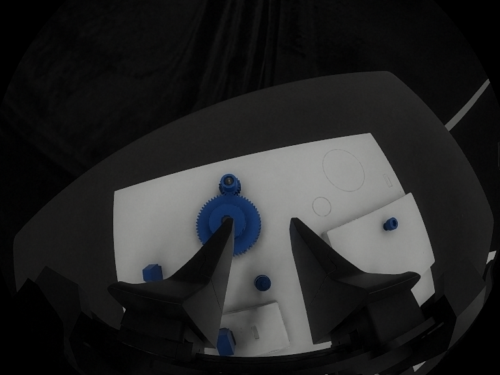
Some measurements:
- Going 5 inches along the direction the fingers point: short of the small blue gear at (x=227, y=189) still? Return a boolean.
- false
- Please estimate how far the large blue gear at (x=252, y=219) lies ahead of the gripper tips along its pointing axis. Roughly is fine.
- approx. 2 inches
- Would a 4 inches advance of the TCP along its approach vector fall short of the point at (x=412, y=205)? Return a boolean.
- false
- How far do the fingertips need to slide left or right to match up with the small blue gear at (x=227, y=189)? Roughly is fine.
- left: 1 inch
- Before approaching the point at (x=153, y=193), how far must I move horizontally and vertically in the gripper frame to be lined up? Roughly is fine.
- left: 5 inches, down: 1 inch
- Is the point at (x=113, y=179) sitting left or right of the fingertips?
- left
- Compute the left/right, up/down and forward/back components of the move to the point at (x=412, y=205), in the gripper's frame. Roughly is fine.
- right: 8 inches, down: 1 inch, forward: 2 inches
